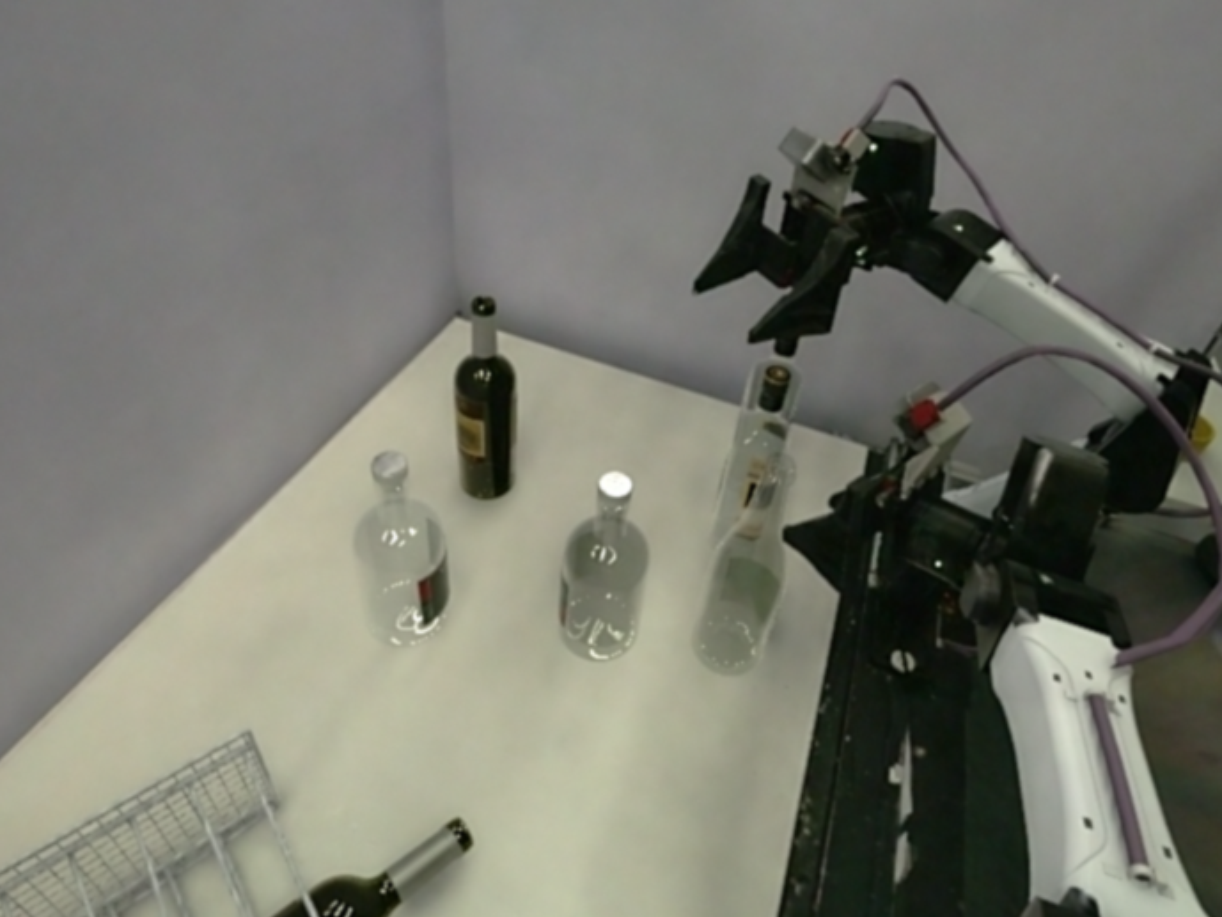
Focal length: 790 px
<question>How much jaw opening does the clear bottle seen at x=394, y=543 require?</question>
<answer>approx. 8.9 cm</answer>
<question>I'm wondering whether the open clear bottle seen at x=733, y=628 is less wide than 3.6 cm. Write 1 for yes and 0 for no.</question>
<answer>0</answer>
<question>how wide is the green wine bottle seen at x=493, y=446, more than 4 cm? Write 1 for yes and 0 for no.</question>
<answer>1</answer>
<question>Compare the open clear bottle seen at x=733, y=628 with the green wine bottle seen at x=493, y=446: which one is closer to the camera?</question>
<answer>the open clear bottle</answer>
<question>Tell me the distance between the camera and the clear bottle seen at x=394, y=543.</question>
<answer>approx. 77.2 cm</answer>
